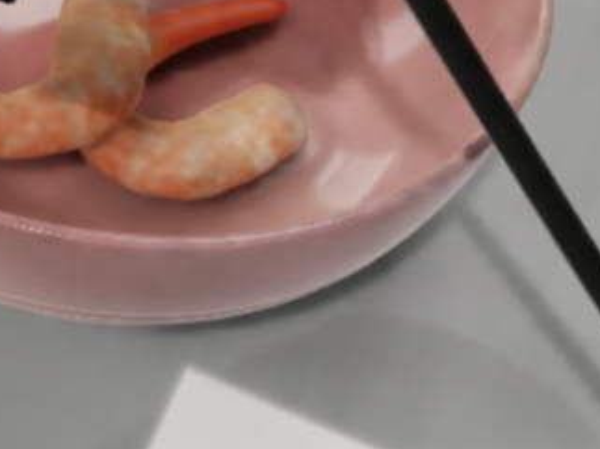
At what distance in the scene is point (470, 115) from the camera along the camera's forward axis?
0.214 metres

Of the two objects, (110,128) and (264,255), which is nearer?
(264,255)

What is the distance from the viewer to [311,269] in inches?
7.01

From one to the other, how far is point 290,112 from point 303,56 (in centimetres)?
2.5

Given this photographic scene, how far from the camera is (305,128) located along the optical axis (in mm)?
231

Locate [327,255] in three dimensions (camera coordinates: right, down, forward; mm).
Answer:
(4, 4, 175)

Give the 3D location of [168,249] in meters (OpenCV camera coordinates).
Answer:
(-0.016, 0.003, 0.162)

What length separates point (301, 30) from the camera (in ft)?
0.831

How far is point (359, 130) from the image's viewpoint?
0.781 feet

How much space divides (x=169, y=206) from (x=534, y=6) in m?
0.072

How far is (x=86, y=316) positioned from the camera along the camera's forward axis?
0.601ft

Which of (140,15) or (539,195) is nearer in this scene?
(539,195)

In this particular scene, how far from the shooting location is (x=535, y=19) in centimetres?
20.3

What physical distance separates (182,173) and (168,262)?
0.057m

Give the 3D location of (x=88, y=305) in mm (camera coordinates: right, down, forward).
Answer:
(-28, 11, 177)

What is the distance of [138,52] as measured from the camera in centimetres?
22.4

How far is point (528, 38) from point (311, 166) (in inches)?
2.00

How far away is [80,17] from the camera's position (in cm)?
22.6

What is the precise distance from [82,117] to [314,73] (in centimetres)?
5.3
